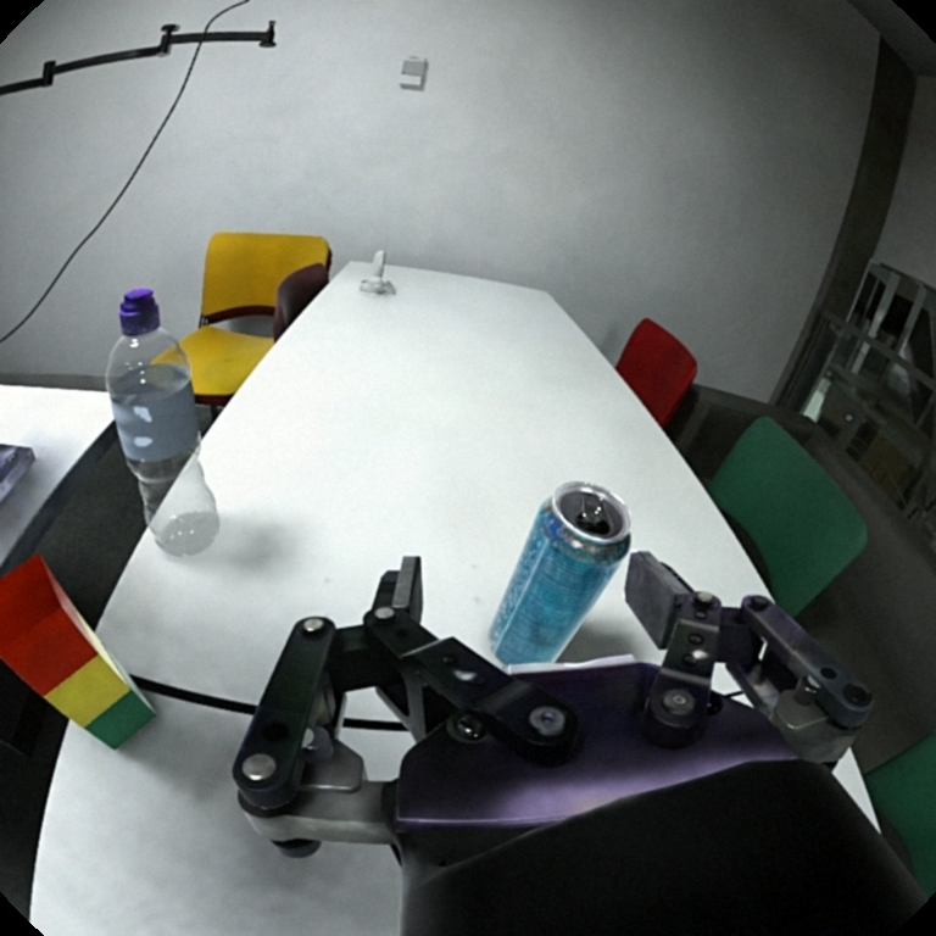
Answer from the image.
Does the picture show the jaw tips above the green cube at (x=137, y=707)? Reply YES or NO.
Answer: YES
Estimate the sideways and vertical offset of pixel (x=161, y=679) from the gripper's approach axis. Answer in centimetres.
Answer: left by 26.3 centimetres, then down by 14.6 centimetres
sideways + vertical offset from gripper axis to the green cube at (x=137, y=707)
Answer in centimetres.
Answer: left by 25.4 centimetres, then down by 13.6 centimetres
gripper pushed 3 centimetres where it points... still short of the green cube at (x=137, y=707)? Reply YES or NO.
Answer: NO
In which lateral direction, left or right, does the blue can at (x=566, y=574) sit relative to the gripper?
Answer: right
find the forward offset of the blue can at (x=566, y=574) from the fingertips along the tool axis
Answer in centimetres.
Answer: 7.8 centimetres
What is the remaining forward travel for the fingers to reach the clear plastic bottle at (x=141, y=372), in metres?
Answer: 0.105 metres
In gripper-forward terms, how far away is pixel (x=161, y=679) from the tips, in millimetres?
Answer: 64 millimetres
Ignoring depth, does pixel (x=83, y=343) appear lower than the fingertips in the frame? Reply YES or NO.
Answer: NO
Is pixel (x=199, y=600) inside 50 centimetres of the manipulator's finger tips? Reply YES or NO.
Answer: YES
